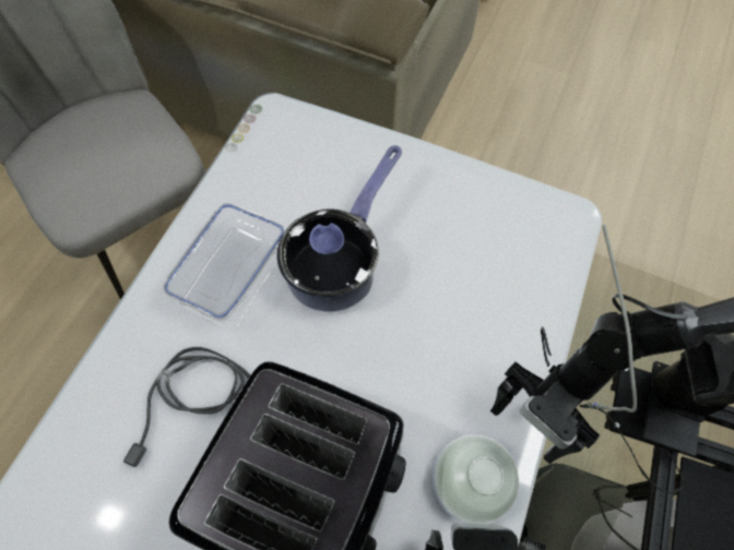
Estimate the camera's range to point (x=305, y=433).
Around 78.9 cm
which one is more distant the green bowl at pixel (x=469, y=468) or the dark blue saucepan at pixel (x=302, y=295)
The dark blue saucepan
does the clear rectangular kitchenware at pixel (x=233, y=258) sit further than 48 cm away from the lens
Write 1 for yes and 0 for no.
1
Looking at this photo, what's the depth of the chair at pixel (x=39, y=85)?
Around 150.5 cm
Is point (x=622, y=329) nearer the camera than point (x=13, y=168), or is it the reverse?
Point (x=622, y=329)
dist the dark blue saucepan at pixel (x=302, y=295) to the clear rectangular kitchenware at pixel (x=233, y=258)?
Around 13.3 cm
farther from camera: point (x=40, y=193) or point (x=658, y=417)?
Point (x=40, y=193)
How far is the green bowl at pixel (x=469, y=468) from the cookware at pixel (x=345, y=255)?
Around 38.5 cm
